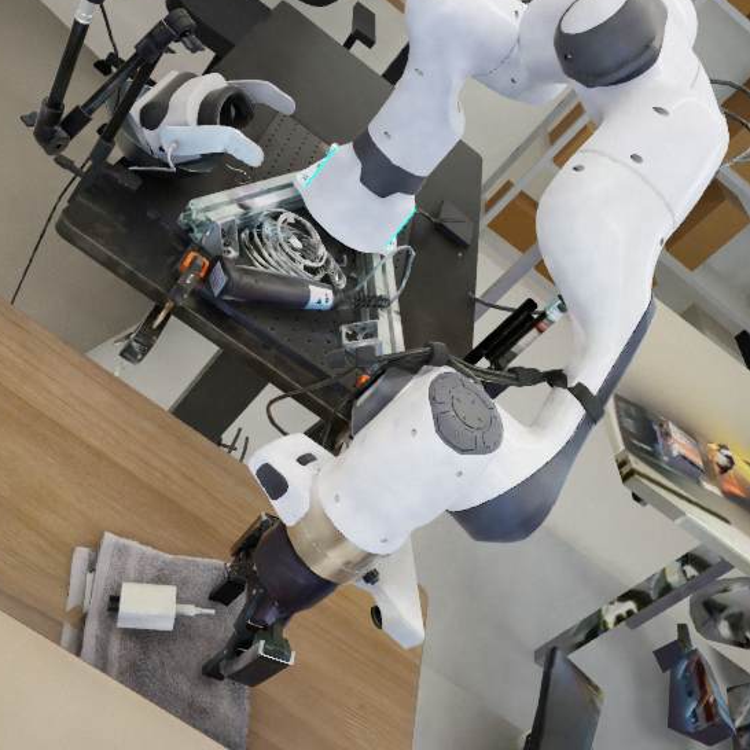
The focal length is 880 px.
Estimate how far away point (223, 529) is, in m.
0.939
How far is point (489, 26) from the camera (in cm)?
107.5
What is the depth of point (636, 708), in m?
2.385
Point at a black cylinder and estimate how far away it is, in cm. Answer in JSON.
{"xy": [246, 290], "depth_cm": 105.2}
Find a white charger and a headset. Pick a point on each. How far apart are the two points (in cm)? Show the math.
White charger: at (150, 603), depth ≈ 77.0 cm
Headset: at (198, 106), depth ≈ 112.2 cm
Gap in the image plane ≈ 51.4 cm
Depth gap = 112.2 - 77.0 = 35.2 cm
Total distance = √(gap in the image plane² + depth gap²) = √(51.4² + 35.2²) = 62.3 cm
